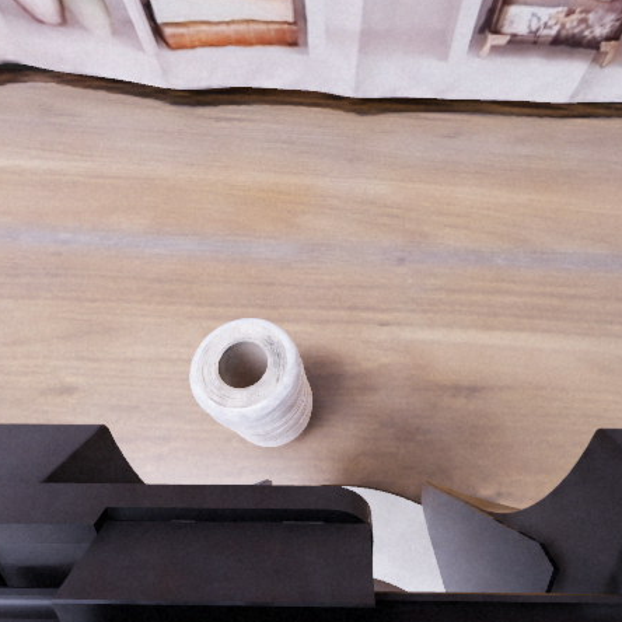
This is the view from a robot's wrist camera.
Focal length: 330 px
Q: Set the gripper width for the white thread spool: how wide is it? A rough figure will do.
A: 5 centimeters
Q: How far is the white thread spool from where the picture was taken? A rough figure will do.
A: 18 centimeters
